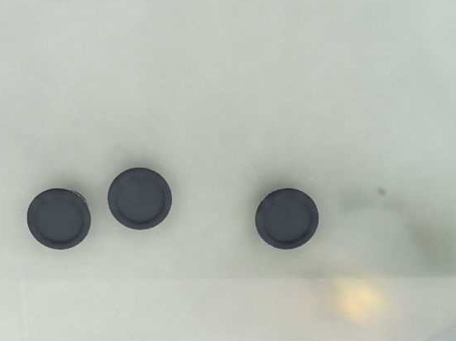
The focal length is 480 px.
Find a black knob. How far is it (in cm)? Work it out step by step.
Location: (274, 220)
Endpoints: (255, 218), (319, 218)
Apparent span = 319 - 255 = 64 px
Physical span ≈ 2.5 cm
Distance = focal length · physical span / apparent span = 480 · 2.5 / 64 = 18.8 cm
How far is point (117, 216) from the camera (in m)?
0.184
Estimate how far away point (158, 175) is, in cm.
18.1
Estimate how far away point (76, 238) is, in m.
0.186
